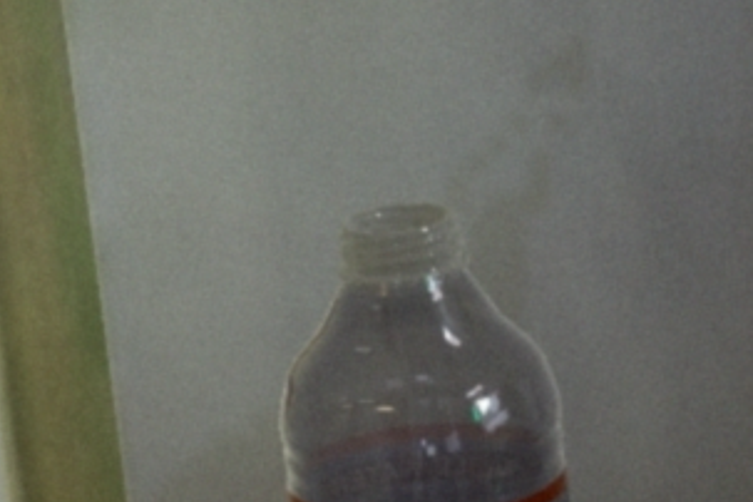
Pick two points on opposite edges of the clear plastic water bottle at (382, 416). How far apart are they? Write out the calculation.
True size ~ 6.2 cm
Edges: (281, 428), (558, 396)
Apparent size = sqrt((558 - 281)**2 + (428 - 396)**2) = 279 px
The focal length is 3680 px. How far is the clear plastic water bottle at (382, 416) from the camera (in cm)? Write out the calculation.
Distance from the camera = focal length * true size / apparent size = 3680 * 6.2 / 279 = 81.8 cm
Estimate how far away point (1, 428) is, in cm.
146.5
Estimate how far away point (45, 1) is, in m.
1.50
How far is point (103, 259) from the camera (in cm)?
141.0
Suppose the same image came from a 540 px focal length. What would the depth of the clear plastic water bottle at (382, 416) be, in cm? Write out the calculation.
Distance from the camera = focal length * true size / apparent size = 540 * 6.2 / 279 = 12.0 cm
